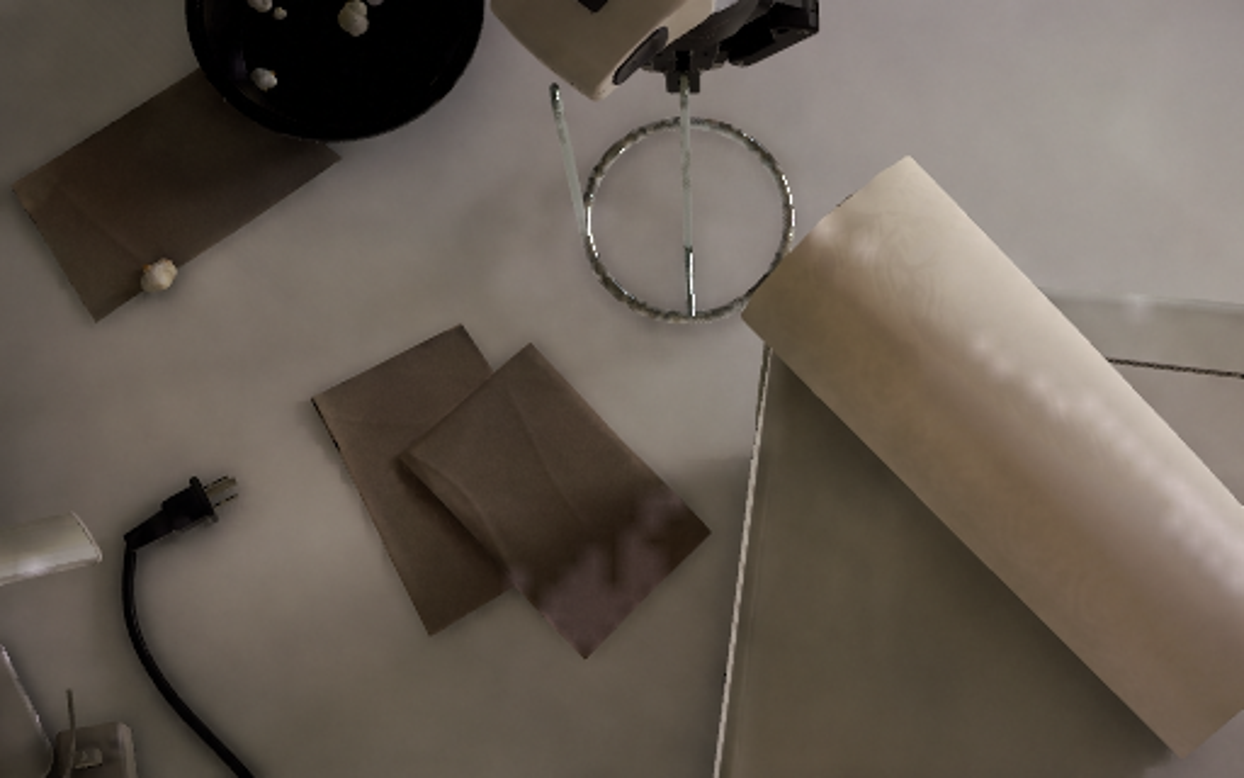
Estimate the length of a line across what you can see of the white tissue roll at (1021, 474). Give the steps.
Physical span ~ 10.1 cm
Edge pixels: (959, 537), (1119, 376)
Apparent span = sqrt((1119 - 959)**2 + (537 - 376)**2) = 227 px
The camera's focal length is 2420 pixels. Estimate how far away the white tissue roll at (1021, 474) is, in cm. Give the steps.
Distance = focal length * physical span / apparent span = 2420 * 10.1 / 227 = 107.7 cm
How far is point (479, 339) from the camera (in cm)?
148.6
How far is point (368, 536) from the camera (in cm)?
145.6
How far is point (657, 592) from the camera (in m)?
1.444
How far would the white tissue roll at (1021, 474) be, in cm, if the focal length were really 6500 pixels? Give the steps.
Distance = focal length * physical span / apparent span = 6500 * 10.1 / 227 = 289.2 cm
